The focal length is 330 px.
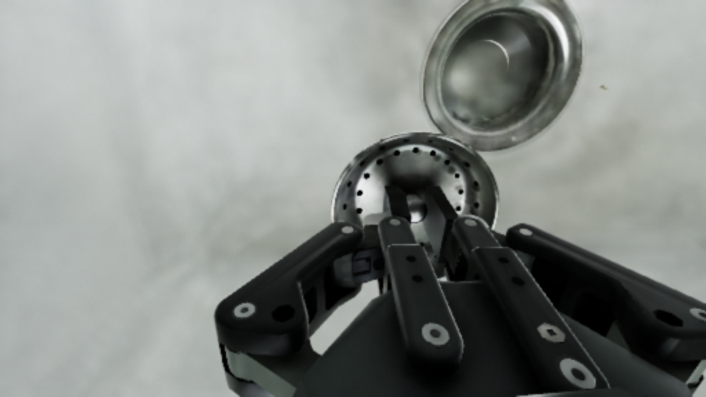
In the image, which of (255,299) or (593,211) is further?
(593,211)

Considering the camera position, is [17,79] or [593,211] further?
[593,211]

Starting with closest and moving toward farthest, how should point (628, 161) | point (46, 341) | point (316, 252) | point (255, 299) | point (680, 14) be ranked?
point (255, 299)
point (316, 252)
point (46, 341)
point (680, 14)
point (628, 161)

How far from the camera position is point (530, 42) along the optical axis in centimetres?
26.0

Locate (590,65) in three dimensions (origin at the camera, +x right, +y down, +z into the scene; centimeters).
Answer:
(17.1, -9.6, 23.8)

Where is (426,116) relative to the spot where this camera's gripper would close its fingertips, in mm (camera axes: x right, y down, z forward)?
(27, -65, 83)

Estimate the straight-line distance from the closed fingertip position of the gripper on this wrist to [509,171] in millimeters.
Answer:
141

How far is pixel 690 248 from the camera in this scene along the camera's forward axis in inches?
11.17

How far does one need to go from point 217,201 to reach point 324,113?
11.2cm

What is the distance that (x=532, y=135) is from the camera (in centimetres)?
26.2

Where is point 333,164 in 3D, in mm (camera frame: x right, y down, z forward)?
(-16, -27, 260)

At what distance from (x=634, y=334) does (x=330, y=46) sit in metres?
0.215

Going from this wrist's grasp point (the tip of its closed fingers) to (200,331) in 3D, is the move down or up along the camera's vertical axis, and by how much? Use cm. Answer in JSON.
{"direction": "down", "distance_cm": 9.3}

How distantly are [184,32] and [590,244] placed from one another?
353 mm

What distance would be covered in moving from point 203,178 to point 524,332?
0.790 feet

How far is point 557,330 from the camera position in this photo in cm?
7.2

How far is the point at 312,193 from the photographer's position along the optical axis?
27.0cm

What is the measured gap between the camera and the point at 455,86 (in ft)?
0.939

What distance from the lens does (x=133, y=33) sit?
7.79 inches

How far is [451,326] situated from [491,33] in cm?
26.5

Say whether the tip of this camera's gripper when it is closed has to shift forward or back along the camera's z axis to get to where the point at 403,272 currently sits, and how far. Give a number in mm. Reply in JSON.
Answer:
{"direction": "back", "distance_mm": 81}

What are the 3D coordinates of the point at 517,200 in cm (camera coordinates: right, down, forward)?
(13.8, 0.2, 27.6)

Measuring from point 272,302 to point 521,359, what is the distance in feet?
0.195

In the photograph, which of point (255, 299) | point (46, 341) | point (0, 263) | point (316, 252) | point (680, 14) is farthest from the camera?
point (680, 14)

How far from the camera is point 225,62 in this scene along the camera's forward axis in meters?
0.225

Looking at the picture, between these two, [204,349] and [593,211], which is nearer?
[204,349]

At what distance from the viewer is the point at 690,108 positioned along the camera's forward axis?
24.5cm
